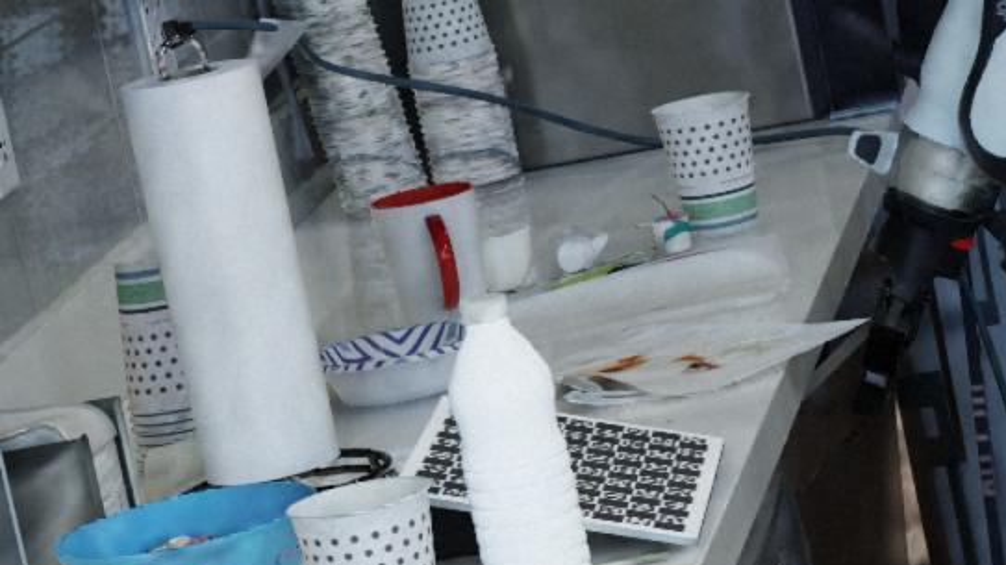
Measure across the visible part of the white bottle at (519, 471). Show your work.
Actual span ≈ 6.6 cm
Edge pixels: (465, 483), (570, 461)
Span in pixels = √((570 - 465)² + (483 - 461)²) = 107 px
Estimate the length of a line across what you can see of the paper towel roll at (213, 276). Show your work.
Actual span ≈ 9.5 cm
Edge pixels: (164, 287), (299, 259)
Span in pixels = √((299 - 164)² + (287 - 259)²) = 138 px
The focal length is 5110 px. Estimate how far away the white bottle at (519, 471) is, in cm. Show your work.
Distance = focal length × actual span / span in pixels = 5110 × 6.6 / 107 = 315.2 cm
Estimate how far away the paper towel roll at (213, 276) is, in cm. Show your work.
Distance = focal length × actual span / span in pixels = 5110 × 9.5 / 138 = 351.8 cm
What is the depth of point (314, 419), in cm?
353.8
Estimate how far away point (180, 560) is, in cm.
324.2
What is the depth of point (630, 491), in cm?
335.8
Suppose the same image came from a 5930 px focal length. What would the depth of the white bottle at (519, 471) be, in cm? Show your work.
Distance = focal length × actual span / span in pixels = 5930 × 6.6 / 107 = 365.8 cm
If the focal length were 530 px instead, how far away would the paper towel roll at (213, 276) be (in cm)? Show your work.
Distance = focal length × actual span / span in pixels = 530 × 9.5 / 138 = 36.5 cm
